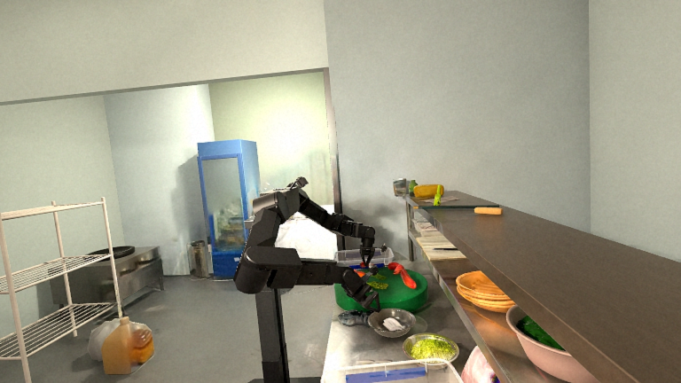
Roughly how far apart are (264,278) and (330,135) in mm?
1364

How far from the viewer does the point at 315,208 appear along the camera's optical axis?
67.45 inches

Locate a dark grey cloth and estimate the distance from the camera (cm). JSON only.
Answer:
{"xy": [358, 318], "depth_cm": 134.3}

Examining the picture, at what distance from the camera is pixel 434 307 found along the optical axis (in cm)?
144.9

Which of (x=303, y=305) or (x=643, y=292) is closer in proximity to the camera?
(x=643, y=292)

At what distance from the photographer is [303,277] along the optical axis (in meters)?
0.988

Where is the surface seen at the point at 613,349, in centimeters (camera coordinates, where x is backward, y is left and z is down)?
(-37.2, -32.0, 18.6)

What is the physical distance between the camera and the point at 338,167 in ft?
6.969

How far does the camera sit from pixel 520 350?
2.437 feet

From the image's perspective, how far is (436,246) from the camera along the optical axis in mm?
1597

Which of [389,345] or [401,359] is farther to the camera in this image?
[389,345]

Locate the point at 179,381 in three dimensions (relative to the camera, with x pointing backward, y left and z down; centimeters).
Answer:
(-228.7, 116.2, 137.3)

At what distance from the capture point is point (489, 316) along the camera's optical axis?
909 mm

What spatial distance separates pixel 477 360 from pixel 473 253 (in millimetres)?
326

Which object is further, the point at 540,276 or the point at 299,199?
the point at 299,199

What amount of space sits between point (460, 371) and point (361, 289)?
399 mm

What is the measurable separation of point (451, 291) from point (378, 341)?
13.90 inches

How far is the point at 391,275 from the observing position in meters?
1.699
